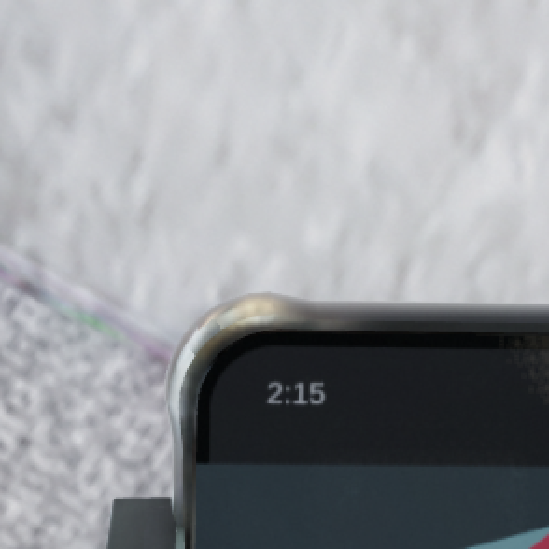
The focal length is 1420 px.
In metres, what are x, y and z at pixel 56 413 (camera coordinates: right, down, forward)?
(-0.031, 0.020, 0.204)

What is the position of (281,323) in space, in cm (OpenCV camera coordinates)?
(0.1, 0.5, 14.6)

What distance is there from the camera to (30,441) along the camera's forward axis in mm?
204

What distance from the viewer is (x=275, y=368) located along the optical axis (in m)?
0.147

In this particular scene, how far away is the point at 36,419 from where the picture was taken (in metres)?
0.204

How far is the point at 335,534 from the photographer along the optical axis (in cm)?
15.0

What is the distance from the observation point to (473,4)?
0.202 m

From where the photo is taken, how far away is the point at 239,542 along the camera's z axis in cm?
14.9

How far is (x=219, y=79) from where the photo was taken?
0.200 meters

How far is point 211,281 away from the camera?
20.3cm

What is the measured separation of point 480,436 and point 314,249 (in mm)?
60

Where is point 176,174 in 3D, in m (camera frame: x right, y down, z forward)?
(-0.014, -0.014, 0.201)

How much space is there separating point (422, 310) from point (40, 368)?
0.074 meters

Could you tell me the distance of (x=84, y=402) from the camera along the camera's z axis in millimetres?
204

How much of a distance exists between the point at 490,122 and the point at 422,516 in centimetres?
7.3
